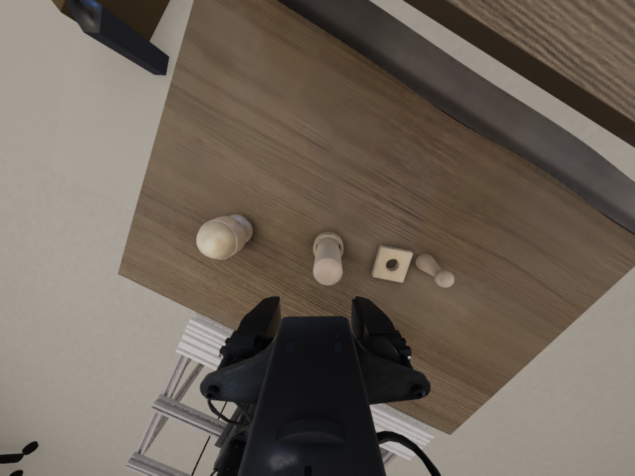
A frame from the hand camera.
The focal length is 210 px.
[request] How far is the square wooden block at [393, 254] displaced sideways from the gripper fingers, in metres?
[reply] Right by 0.103 metres
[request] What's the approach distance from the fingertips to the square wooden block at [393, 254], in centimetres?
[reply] 12.7 centimetres
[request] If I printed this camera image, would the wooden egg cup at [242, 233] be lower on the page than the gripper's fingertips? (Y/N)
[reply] N
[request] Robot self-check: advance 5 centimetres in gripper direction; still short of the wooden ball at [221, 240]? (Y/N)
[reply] Y
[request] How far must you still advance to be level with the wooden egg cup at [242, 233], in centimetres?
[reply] 10.5 centimetres
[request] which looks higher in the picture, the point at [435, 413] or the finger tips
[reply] The finger tips
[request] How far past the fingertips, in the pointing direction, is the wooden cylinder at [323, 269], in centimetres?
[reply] 5.2 centimetres
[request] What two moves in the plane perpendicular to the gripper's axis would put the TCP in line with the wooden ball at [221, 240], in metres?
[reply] Left by 0.101 metres, then up by 0.035 metres
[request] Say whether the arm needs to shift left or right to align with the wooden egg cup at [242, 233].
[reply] Left
